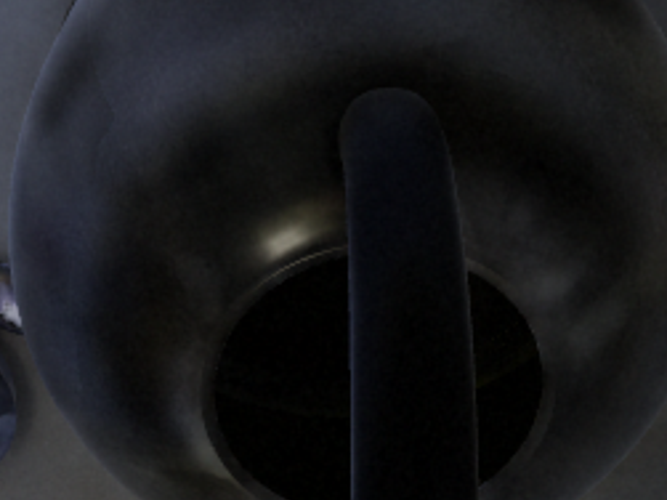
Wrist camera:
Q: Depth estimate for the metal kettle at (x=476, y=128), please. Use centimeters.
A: 23.3 centimeters
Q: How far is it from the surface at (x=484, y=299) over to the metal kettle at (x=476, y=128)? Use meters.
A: 0.164 meters
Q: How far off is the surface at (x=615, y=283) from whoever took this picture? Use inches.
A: 9.7 inches
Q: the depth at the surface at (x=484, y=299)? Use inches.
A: 15.4 inches
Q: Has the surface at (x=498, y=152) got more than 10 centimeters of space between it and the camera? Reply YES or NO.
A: YES
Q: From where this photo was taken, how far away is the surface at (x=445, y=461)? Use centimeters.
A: 15.1 centimeters
